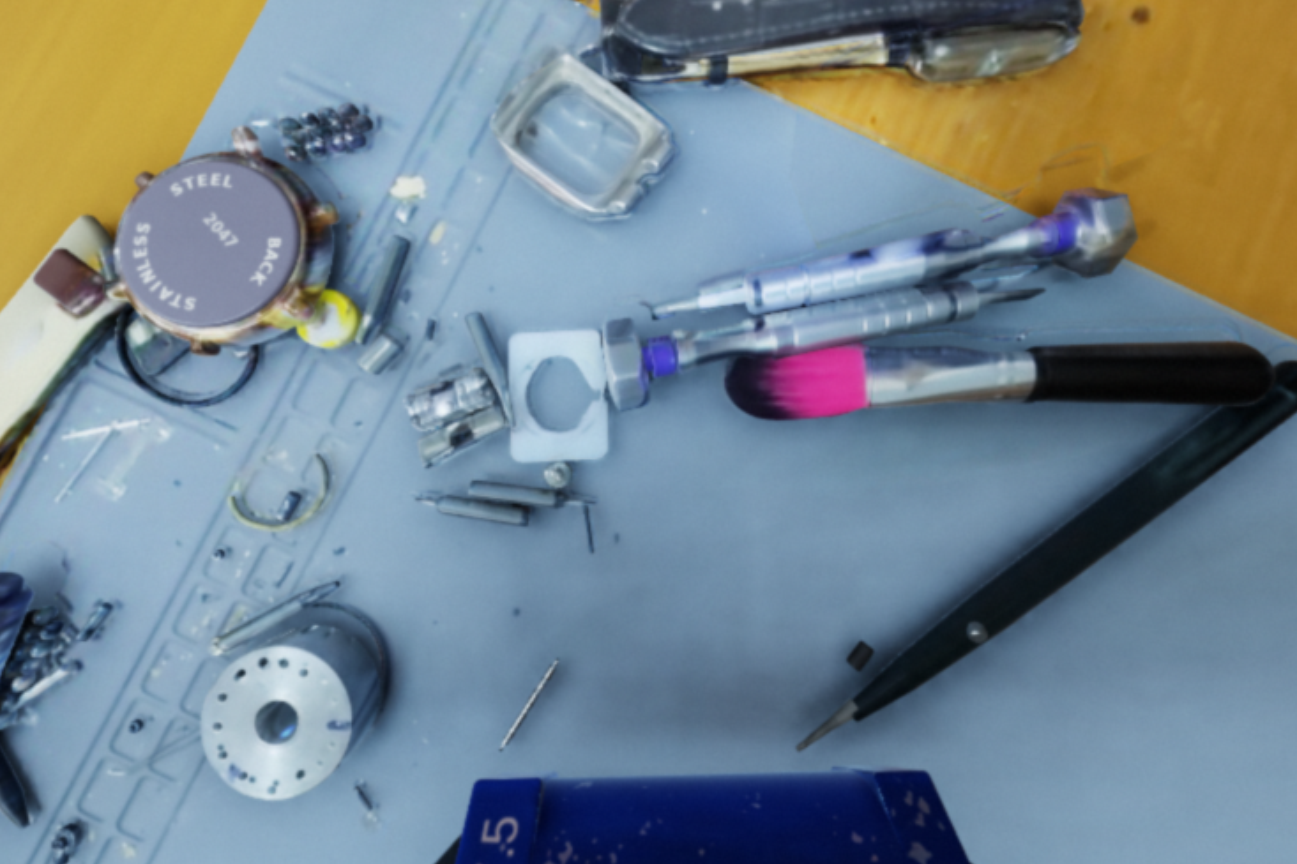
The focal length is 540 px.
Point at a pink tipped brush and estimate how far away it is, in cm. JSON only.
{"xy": [824, 394], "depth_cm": 12.6}
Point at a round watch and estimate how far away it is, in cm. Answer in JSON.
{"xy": [228, 250], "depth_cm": 11.9}
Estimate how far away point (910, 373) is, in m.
0.125
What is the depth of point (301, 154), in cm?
13.2
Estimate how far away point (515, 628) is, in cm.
13.0
